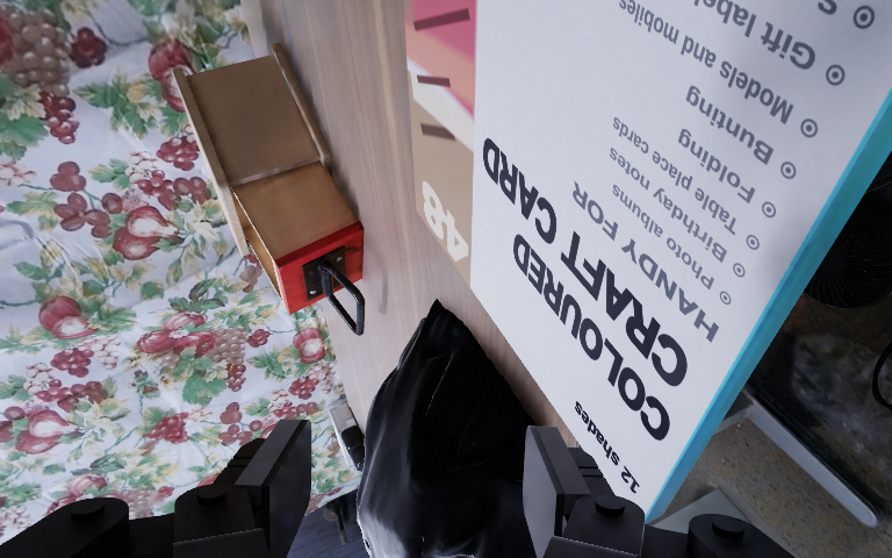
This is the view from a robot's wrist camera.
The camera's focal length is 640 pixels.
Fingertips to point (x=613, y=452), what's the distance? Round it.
13 centimeters
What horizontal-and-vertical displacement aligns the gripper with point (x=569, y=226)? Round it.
5 centimeters right and 5 centimeters up
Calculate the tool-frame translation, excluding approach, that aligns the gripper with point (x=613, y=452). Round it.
8 centimeters right and 4 centimeters down
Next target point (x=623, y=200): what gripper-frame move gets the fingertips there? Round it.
6 centimeters right, 6 centimeters up and 5 centimeters forward
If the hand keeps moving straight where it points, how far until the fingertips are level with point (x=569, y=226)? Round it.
8 centimeters
